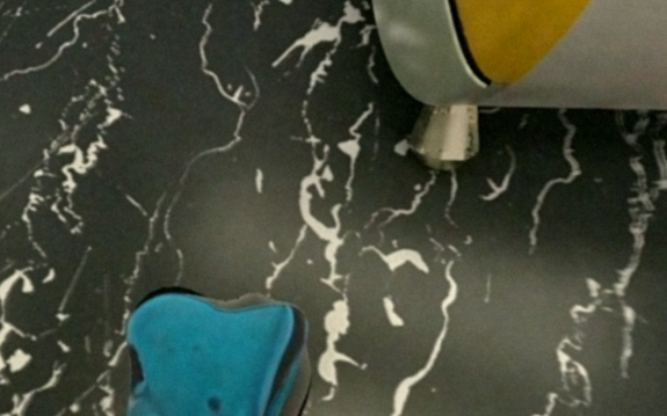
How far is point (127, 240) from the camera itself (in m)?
0.225

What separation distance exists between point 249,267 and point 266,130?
5.9 cm

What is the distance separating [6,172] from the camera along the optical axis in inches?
9.03

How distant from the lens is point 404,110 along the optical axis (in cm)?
26.8

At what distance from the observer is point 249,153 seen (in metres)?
0.249

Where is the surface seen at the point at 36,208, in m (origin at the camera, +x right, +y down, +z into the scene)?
(-0.115, 0.000, 0.225)

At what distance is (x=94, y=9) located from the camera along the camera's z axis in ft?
0.882

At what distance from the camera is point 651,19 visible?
131 millimetres

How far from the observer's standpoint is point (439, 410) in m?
0.218

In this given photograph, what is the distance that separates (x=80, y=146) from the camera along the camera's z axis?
0.239m

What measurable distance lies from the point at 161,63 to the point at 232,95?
35mm

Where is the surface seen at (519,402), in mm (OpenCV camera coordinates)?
(58, 64, 224)

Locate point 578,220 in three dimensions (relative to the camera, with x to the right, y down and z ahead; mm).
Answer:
(89, 4, 257)

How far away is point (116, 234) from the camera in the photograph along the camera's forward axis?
0.741ft
